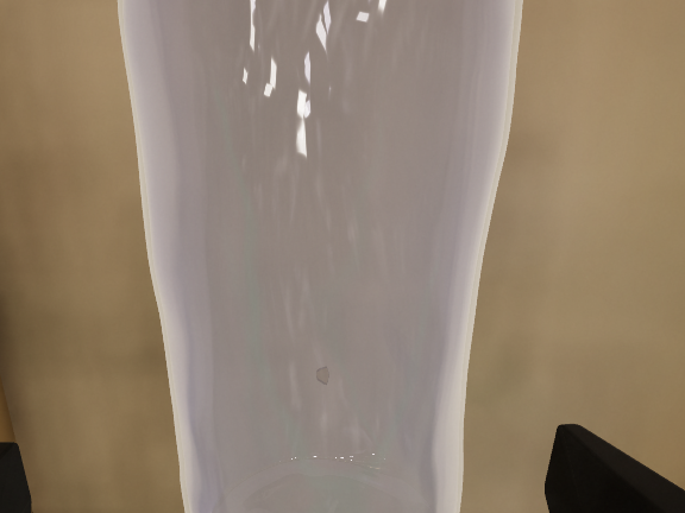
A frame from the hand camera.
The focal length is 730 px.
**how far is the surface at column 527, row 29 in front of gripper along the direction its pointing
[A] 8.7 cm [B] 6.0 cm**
B

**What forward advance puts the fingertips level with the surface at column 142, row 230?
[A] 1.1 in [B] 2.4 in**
B

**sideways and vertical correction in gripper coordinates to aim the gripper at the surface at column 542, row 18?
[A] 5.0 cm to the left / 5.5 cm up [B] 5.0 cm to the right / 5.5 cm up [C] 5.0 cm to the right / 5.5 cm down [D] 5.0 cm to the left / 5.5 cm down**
B

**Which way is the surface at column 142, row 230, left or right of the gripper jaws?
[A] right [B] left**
B

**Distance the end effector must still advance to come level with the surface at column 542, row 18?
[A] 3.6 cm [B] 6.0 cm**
B

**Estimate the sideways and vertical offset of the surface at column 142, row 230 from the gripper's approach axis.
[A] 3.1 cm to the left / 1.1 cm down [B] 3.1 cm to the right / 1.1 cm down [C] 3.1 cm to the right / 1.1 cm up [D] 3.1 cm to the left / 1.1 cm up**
D

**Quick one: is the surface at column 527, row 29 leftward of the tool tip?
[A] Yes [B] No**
B

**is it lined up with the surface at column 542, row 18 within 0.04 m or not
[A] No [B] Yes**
A

